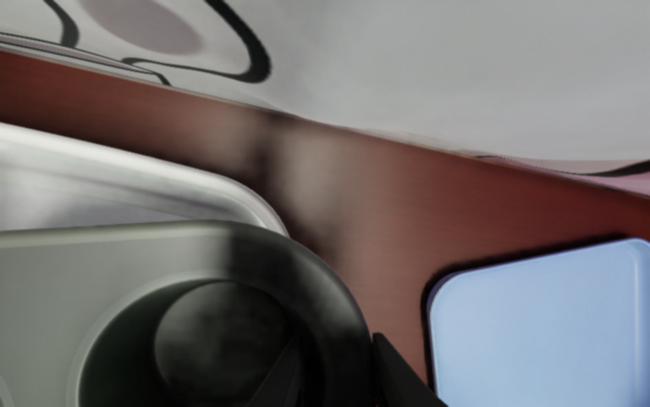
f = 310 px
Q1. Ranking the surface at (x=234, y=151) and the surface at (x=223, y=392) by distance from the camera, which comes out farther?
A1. the surface at (x=234, y=151)

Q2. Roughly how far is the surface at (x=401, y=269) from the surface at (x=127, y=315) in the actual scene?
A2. 198 millimeters

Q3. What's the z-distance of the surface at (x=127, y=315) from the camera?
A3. 85 millimeters

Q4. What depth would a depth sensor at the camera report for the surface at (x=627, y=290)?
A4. 281 millimeters

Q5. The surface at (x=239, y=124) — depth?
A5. 213 millimeters

